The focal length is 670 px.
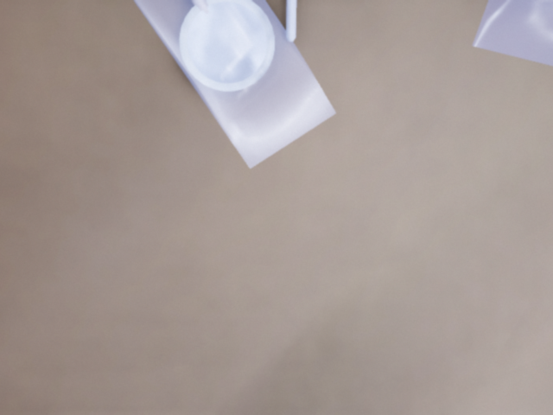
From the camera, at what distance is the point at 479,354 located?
190 mm

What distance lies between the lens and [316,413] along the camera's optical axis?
19.2 centimetres

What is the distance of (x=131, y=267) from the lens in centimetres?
17.7

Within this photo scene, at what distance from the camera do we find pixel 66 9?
0.159 m

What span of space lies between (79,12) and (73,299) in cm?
7.3

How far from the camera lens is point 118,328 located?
182 mm

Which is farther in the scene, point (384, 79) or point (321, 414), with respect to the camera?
point (321, 414)

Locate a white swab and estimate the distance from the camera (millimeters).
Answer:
(290, 17), 159 millimeters

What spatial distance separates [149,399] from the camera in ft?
0.618

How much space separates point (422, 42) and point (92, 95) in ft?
0.270

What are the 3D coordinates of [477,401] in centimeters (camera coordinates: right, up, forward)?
(5.8, -5.6, 19.4)

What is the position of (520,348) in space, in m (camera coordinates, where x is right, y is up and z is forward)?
(0.070, -0.040, 0.190)

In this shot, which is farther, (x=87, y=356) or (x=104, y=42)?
(x=87, y=356)

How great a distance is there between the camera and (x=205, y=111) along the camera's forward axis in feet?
0.549

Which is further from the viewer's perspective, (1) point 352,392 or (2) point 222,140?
(1) point 352,392

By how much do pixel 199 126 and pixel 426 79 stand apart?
58 millimetres

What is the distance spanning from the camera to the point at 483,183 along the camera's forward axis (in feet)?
0.578

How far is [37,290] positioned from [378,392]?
9.8 cm
